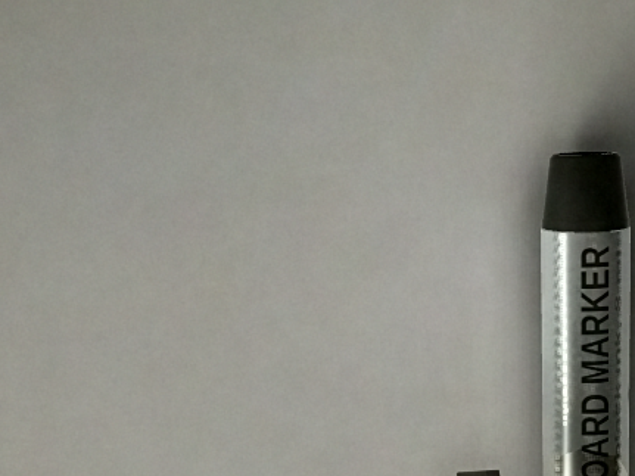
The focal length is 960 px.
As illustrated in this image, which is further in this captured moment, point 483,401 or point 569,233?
point 483,401

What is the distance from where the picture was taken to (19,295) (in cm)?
18.3

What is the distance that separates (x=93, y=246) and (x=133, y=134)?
0.072 feet

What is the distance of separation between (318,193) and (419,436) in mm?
50

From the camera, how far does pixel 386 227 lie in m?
0.174

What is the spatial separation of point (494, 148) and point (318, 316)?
0.146 ft

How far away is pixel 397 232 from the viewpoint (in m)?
0.174

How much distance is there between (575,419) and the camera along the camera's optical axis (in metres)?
0.160

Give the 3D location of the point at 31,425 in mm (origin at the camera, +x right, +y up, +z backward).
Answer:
(-55, -36, -187)

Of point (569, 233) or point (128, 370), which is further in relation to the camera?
point (128, 370)

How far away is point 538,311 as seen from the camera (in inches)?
6.84

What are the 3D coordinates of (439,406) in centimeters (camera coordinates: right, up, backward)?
(2.3, -3.2, -17.9)

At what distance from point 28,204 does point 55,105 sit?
1.9 centimetres

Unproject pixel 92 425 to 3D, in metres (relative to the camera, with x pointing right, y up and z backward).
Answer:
(-0.043, -0.036, -0.186)

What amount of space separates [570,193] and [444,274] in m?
0.030

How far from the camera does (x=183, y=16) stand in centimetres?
17.1

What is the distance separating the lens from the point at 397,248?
0.572 ft

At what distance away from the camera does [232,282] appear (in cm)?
17.9

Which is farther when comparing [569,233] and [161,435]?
[161,435]

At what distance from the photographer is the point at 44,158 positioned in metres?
0.178

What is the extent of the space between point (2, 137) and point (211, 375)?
0.057 metres
